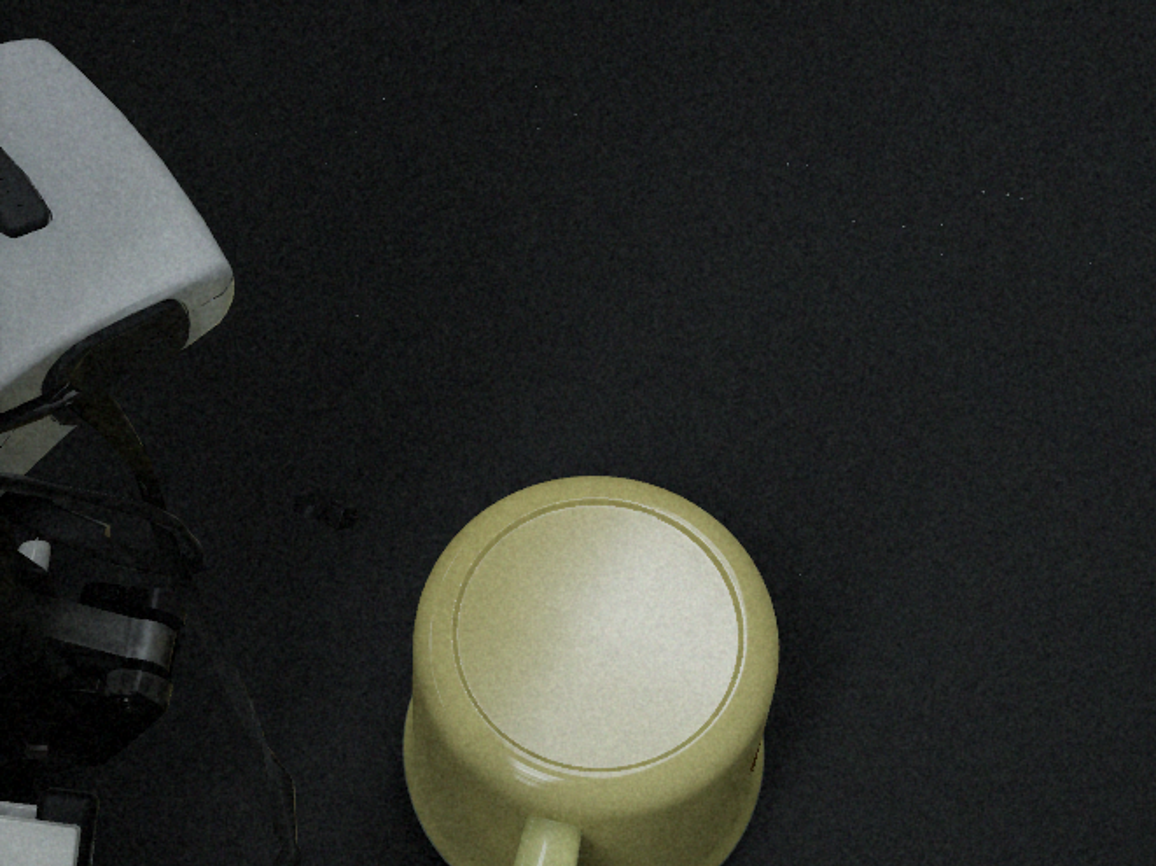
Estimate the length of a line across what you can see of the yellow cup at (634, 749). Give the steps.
True span ≈ 8.9 cm
Endpoints: (404, 726), (763, 762)
Span in pixels = √((763 − 404)² + (762 − 726)²) = 361 px
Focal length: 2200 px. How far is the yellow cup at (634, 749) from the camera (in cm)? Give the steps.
Distance = focal length × true span / span in pixels = 2200 × 8.9 / 361 = 54.2 cm
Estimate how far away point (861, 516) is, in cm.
62.2
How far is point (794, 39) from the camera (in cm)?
68.8
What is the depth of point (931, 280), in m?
0.66
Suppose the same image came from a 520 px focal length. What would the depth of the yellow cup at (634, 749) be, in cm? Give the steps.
Distance = focal length × true span / span in pixels = 520 × 8.9 / 361 = 12.8 cm
